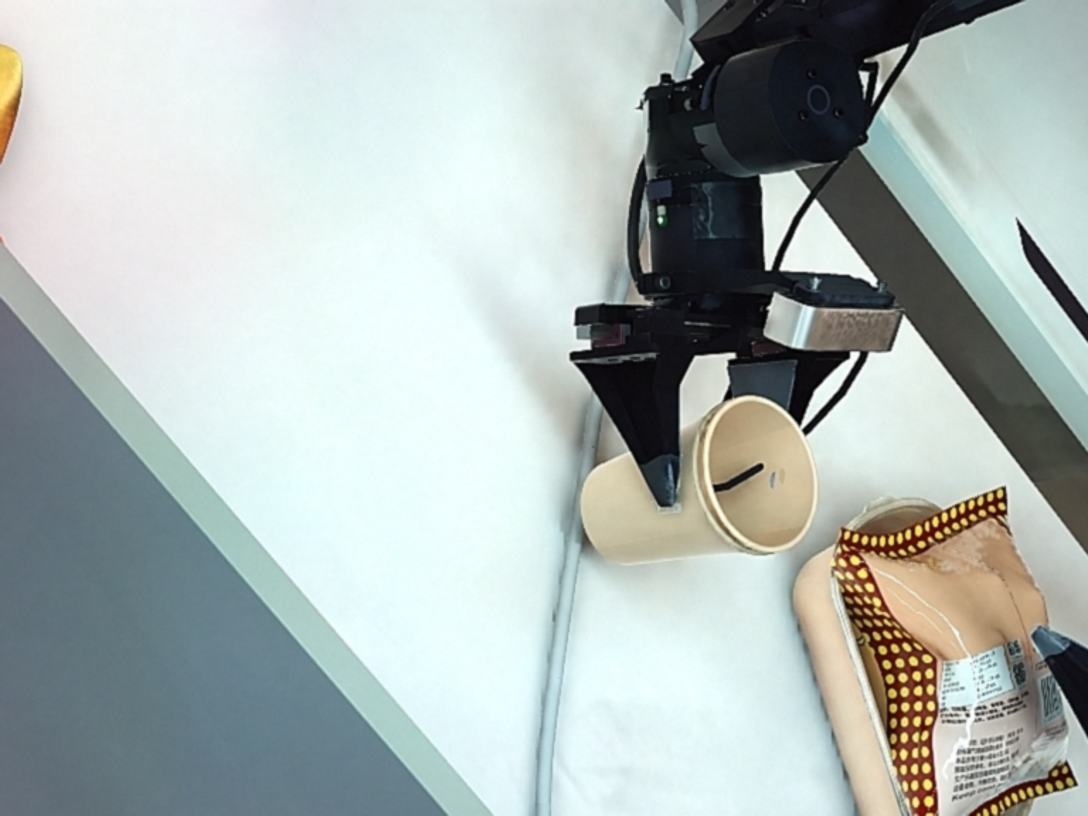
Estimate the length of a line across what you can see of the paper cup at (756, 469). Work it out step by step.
Real size ≈ 7.7 cm
Edges: (733, 399), (783, 550)
Size in the image = √((783 − 733)² + (550 − 399)²) = 159 px
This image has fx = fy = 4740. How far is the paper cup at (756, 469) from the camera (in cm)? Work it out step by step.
Depth = focal length × real size / size in the image = 4740 × 7.7 / 159 = 229.5 cm
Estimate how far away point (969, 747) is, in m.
2.400
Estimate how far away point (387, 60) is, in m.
2.331
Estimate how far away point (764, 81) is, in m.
2.226
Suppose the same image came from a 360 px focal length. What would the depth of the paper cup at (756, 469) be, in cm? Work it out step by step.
Depth = focal length × real size / size in the image = 360 × 7.7 / 159 = 17.4 cm
